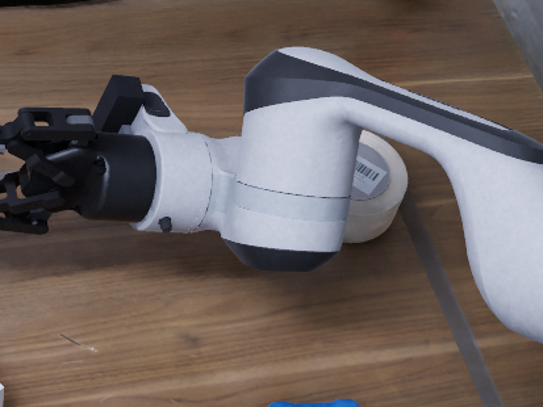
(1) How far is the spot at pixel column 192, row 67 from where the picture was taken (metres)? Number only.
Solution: 1.36
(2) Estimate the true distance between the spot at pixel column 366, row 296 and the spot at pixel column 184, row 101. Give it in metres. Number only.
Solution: 0.30
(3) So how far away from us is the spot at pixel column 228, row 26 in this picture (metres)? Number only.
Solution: 1.41
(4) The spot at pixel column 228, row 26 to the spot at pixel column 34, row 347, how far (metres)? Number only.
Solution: 0.49
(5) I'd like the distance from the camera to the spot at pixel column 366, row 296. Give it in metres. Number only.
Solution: 1.21
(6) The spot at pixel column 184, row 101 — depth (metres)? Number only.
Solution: 1.33
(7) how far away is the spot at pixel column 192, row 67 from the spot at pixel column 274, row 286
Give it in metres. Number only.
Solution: 0.30
